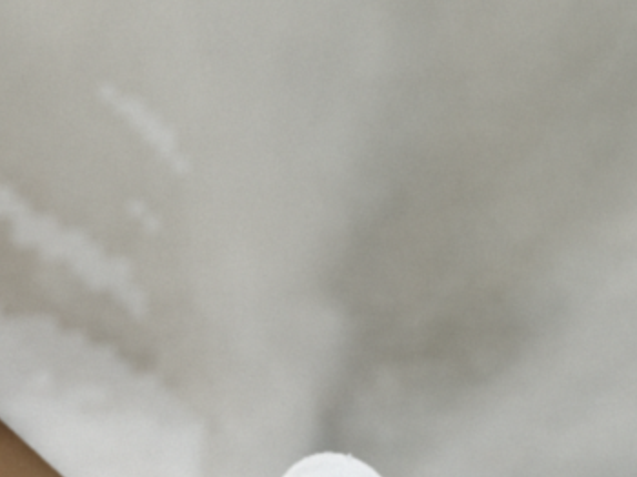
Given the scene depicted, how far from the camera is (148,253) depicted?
2.75 inches

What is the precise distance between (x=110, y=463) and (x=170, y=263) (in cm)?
11.2

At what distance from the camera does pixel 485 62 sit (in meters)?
0.056

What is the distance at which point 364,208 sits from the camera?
0.066 m

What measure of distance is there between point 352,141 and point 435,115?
1.3cm

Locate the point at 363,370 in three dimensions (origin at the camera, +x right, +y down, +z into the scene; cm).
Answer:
(1.2, 3.9, 9.0)

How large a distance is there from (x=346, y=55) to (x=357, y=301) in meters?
0.047

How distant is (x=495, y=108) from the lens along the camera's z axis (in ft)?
0.192

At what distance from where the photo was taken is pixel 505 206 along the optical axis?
0.067 meters

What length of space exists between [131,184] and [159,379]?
2.38 inches

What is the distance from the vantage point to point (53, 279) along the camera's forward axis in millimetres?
73

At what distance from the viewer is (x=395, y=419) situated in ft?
0.339

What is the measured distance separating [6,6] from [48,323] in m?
0.066

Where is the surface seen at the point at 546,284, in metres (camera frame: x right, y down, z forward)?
(0.049, 0.012, 0.076)

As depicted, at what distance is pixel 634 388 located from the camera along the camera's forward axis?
96mm

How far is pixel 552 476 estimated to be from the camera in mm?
125

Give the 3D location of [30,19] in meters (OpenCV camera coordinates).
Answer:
(-0.041, -0.029, 0.051)

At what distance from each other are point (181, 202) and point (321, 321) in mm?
41
